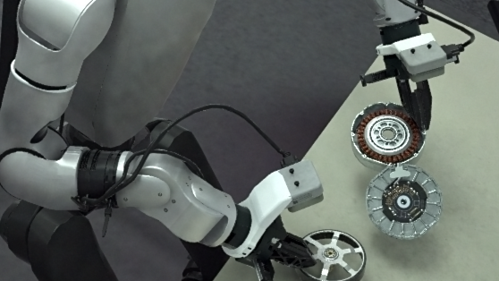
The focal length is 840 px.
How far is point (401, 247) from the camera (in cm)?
107.2
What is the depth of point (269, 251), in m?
0.93
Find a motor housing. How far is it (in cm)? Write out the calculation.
Pixel: (388, 205)
Endpoints: (378, 102), (413, 238)
Apparent size = sqrt((413 - 378)**2 + (238 - 102)**2) = 140 px
Real size ~ 18.9 cm
Distance = focal length * real size / apparent size = 840 * 18.9 / 140 = 113.4 cm
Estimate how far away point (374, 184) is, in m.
1.04
